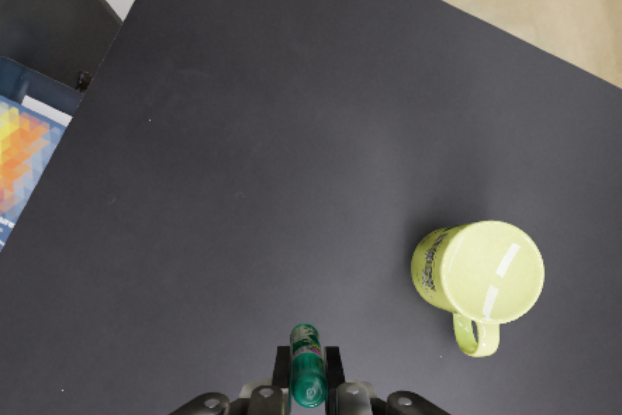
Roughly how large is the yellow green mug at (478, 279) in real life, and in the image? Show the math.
Actual span ~ 9.3 cm
Opposite edges: (441, 308), (532, 240)
Span in pixels = sqrt((532 - 441)**2 + (308 - 240)**2) = 114 px
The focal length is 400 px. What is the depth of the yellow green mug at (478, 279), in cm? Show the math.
Distance = focal length * actual span / span in pixels = 400 * 9.3 / 114 = 32.6 cm
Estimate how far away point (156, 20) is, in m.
0.434
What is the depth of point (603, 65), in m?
1.185
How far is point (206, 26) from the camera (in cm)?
43.3
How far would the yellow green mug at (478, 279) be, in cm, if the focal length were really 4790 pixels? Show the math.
Distance = focal length * actual span / span in pixels = 4790 * 9.3 / 114 = 390.8 cm
